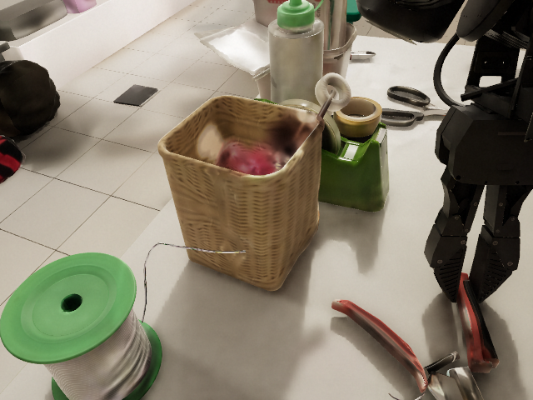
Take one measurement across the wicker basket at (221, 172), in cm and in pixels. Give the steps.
True size: about 16.8 cm
Edges: (157, 145), (319, 186)
Size in pixels = sqrt((319 - 157)^2 + (186 - 145)^2) = 167 px
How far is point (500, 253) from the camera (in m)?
0.372
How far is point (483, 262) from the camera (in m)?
0.382
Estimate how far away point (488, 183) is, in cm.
33.0
